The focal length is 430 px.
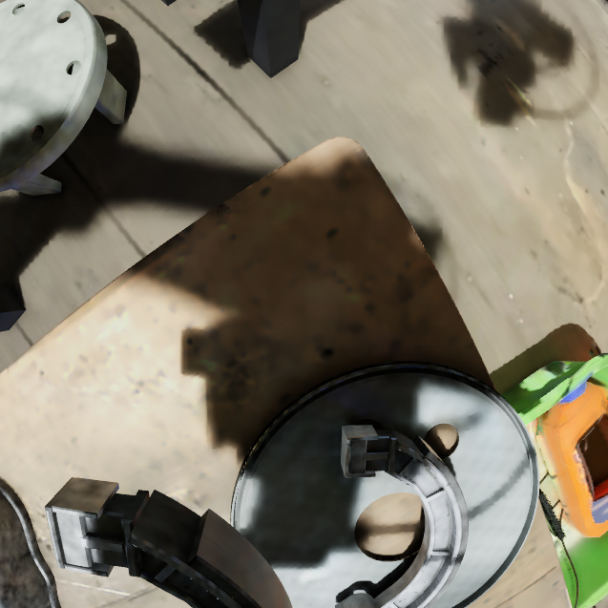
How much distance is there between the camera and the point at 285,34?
0.391 metres

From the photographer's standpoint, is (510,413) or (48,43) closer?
(510,413)

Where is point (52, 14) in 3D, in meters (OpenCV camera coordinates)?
(-0.254, -0.317, 0.335)

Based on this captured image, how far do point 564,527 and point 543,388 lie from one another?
0.873 ft

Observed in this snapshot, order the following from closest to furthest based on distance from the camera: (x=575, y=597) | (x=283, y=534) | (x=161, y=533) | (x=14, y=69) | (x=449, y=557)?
(x=161, y=533) < (x=449, y=557) < (x=283, y=534) < (x=14, y=69) < (x=575, y=597)

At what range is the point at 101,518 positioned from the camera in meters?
0.090

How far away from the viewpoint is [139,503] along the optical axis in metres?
0.096

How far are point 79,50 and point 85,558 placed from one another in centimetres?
43.8

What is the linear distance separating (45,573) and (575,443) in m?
0.540

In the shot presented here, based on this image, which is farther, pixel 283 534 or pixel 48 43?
pixel 48 43

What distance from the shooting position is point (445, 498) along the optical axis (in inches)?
7.79

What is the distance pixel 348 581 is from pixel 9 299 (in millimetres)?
501

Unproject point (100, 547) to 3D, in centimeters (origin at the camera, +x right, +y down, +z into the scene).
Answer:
(-5.1, 6.0, 8.8)

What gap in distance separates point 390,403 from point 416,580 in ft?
0.336

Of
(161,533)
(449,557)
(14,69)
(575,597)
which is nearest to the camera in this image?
(161,533)

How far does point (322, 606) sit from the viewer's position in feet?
0.721

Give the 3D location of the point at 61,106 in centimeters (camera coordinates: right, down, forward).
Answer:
(-22.5, -19.6, 34.1)

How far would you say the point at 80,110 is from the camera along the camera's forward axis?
349 mm

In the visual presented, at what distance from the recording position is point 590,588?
0.390m

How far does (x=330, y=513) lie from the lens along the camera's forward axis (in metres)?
0.217

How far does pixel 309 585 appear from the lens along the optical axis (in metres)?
0.219

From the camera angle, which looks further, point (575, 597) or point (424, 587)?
point (575, 597)

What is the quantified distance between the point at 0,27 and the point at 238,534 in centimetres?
54.4
